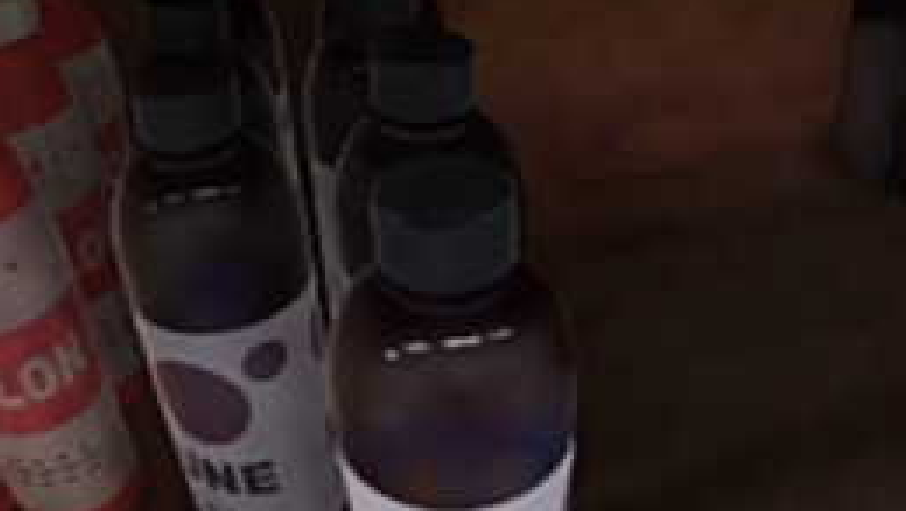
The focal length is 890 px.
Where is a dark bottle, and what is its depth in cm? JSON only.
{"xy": [456, 453], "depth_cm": 19.6}
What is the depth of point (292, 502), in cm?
31.0
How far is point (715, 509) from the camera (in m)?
0.34
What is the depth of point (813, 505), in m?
0.34
